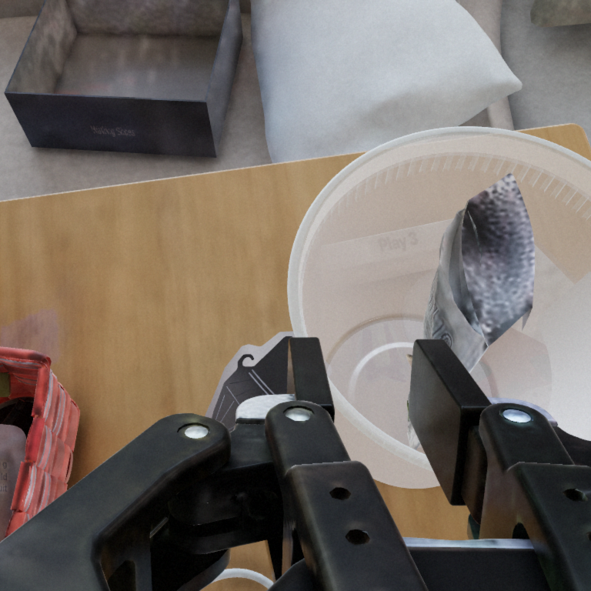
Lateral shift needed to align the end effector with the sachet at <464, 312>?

right: 4 centimeters

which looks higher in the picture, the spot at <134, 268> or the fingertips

the spot at <134, 268>

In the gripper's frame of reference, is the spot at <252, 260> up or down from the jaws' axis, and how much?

down: 3 centimeters

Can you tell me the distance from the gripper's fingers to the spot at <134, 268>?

22 centimeters

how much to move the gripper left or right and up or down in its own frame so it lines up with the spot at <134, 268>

left: 9 centimeters; down: 3 centimeters

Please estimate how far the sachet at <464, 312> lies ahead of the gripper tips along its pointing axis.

5 centimeters

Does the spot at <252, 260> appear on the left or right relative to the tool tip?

left

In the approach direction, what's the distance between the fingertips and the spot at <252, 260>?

20 centimeters

